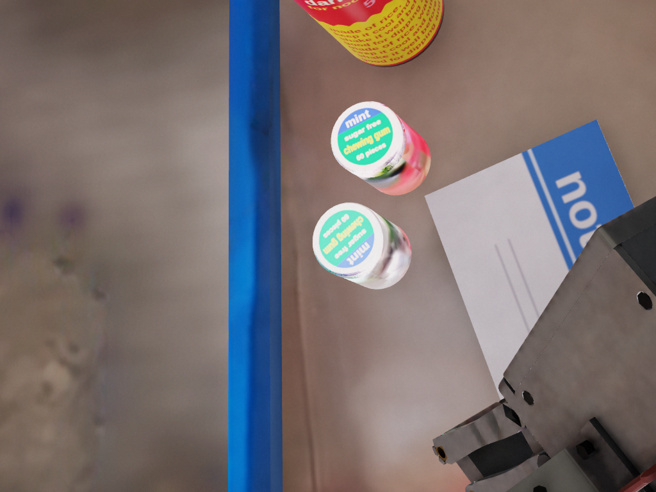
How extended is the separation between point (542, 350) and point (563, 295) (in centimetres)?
2.3

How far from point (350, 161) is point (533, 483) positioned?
0.531 meters

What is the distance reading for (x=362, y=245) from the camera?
82.0 centimetres

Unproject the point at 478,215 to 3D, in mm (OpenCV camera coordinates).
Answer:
(108, -22, 864)

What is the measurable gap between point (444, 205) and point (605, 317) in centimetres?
59.6

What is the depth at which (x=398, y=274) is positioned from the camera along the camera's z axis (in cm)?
86.7

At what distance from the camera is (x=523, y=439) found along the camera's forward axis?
0.394 metres

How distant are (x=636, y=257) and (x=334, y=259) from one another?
0.562 m

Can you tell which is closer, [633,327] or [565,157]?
[633,327]

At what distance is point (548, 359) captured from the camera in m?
0.309

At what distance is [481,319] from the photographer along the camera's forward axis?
0.850 meters

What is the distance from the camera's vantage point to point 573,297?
28.9 cm

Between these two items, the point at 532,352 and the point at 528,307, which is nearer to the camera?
the point at 532,352

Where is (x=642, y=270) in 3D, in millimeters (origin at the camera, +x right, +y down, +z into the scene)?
(70, 5, 266)

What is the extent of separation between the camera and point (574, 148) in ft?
2.778

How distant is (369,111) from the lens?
2.723ft

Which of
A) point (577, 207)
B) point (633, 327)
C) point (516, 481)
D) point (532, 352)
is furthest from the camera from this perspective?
point (577, 207)

